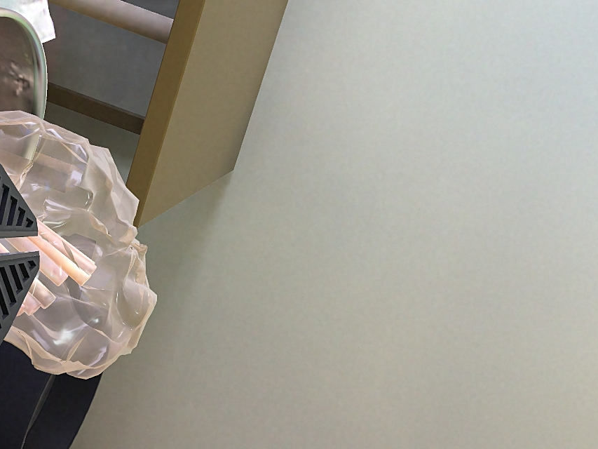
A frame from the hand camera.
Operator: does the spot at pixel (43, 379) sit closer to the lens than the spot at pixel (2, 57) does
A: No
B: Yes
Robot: A
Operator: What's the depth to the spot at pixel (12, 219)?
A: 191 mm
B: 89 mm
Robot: A
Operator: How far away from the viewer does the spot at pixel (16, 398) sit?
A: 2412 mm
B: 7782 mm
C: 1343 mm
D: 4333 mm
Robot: C
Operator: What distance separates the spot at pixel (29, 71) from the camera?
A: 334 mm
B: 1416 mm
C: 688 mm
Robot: A
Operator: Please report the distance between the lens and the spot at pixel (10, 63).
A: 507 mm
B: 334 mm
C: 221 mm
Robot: B
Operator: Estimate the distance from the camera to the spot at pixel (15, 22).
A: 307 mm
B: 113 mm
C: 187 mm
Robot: A
